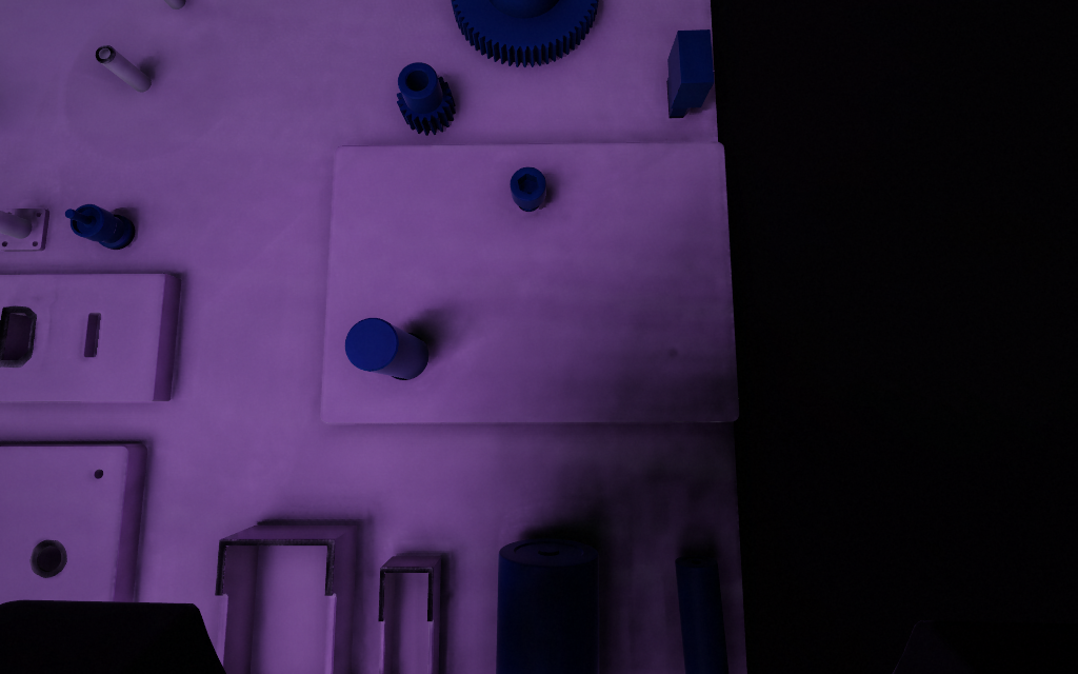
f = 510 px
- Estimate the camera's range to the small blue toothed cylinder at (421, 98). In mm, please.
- 192 mm
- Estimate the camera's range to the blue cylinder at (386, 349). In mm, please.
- 149 mm
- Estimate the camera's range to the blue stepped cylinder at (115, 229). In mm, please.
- 198 mm
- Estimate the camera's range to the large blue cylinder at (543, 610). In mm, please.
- 154 mm
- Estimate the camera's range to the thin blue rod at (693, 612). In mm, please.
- 172 mm
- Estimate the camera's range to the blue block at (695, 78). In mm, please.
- 184 mm
